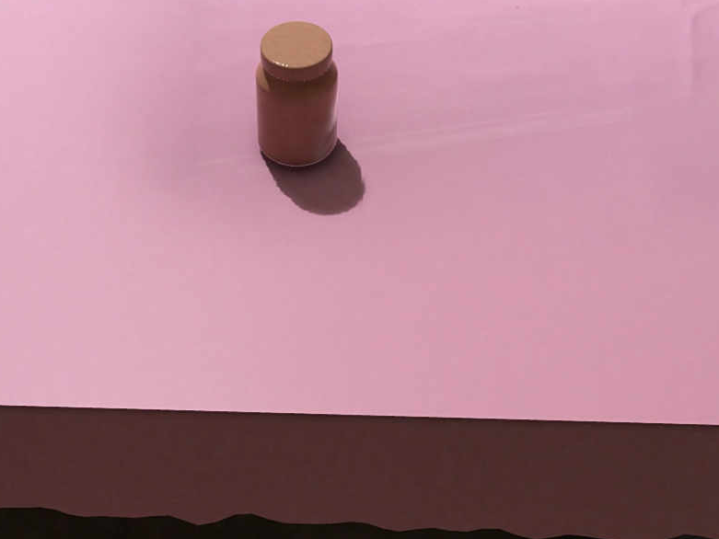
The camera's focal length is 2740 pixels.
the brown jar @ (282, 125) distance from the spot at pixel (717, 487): 0.41 m
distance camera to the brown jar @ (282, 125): 1.99 m
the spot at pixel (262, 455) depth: 1.90 m
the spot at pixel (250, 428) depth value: 1.87 m
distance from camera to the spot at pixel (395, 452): 1.89 m
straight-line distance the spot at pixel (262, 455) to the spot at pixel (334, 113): 0.27 m
